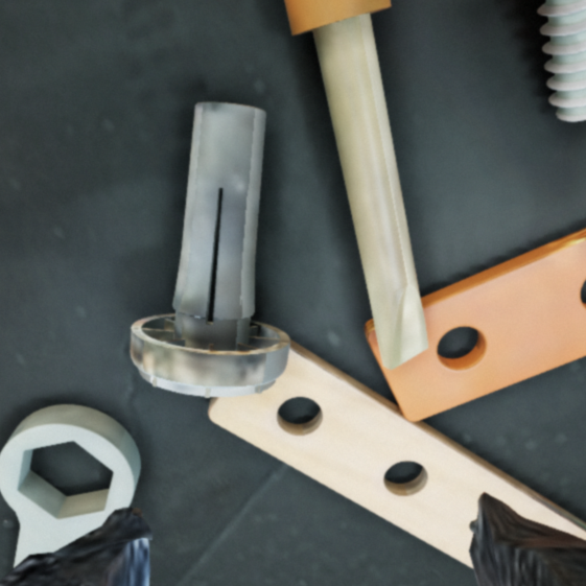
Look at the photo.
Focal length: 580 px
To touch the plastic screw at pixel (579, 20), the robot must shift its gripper 52 mm right, 68 mm up and 55 mm forward.
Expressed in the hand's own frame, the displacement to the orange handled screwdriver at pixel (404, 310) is 25 mm right, 9 mm up and 55 mm forward.
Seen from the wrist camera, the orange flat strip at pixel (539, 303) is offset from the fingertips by 60 mm right.
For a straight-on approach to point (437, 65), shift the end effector 31 mm right and 60 mm up.
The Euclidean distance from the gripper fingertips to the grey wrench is 83 mm.
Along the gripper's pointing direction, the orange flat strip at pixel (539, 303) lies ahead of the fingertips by 64 mm.
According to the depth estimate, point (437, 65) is 127 mm from the camera.
